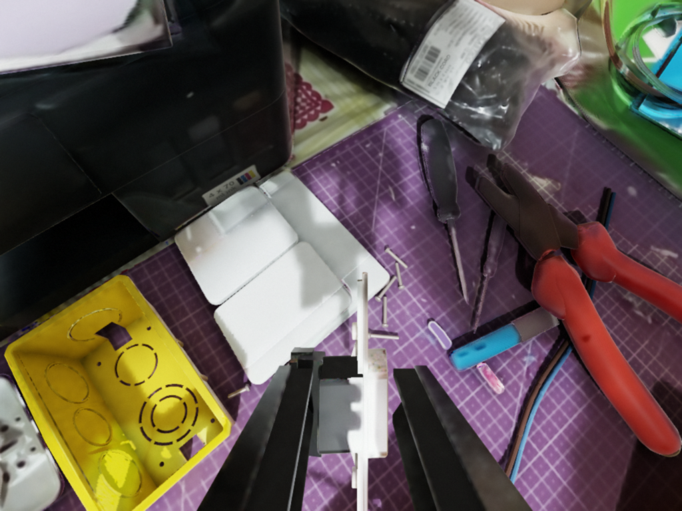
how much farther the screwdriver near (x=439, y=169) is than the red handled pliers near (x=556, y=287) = 3.7 cm
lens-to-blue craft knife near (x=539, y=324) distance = 23.8 cm
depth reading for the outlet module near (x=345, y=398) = 12.0 cm
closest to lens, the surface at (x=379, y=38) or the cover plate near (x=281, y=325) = the cover plate near (x=281, y=325)
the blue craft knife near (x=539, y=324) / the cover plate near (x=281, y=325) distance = 17.1 cm
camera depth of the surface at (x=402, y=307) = 24.4 cm
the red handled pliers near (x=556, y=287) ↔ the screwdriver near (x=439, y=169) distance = 11.2 cm
